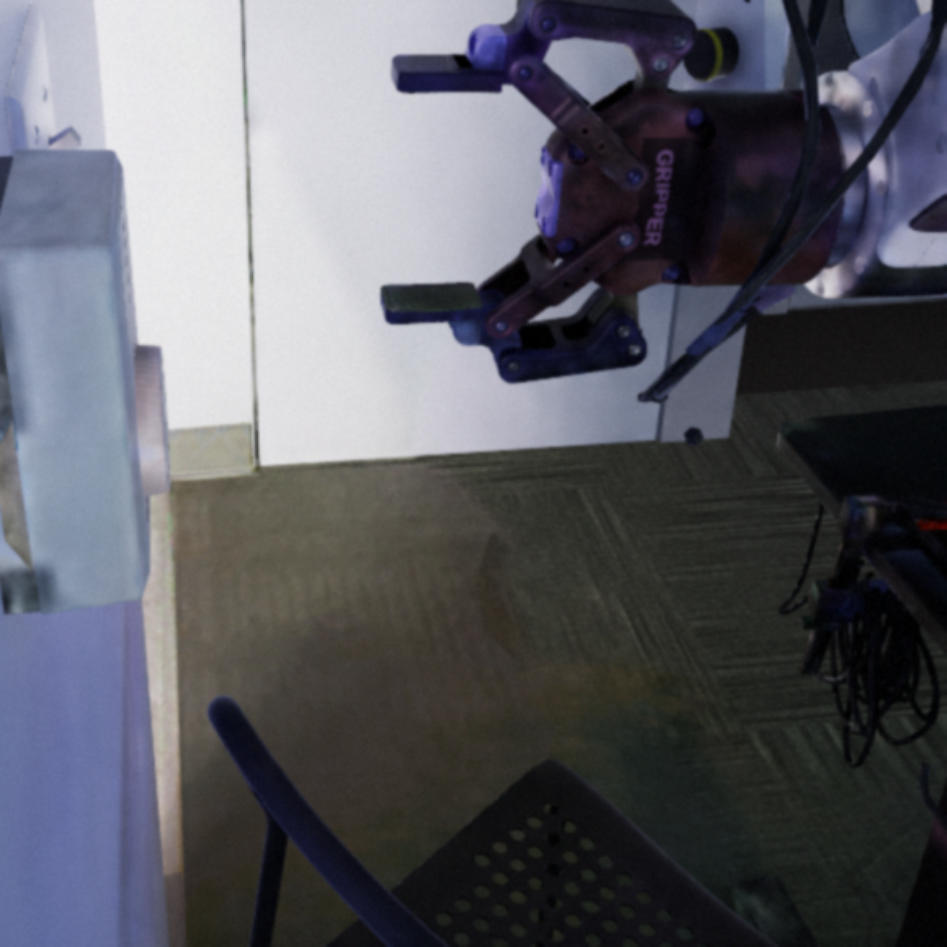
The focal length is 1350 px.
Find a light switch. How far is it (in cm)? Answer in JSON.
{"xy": [29, 107], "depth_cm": 48.3}
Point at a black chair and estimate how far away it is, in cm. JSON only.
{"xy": [287, 807], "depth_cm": 81.9}
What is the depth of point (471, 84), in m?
0.476
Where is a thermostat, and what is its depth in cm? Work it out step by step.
Position in the image: (65, 552)
Edges: (30, 148), (70, 611)
Size in pixels = sqrt((70 - 30)**2 + (611 - 148)**2) = 465 px
Real size ~ 13.1 cm
Depth = focal length * real size / size in pixels = 1350 * 13.1 / 465 = 38.0 cm
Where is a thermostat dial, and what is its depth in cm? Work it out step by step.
Position in the image: (157, 420)
Edges: (147, 345), (156, 493)
Size in pixels = sqrt((156 - 147)**2 + (493 - 345)**2) = 148 px
Real size ~ 4.3 cm
Depth = focal length * real size / size in pixels = 1350 * 4.3 / 148 = 39.2 cm
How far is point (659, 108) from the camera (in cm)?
48.8
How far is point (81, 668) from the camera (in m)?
0.606
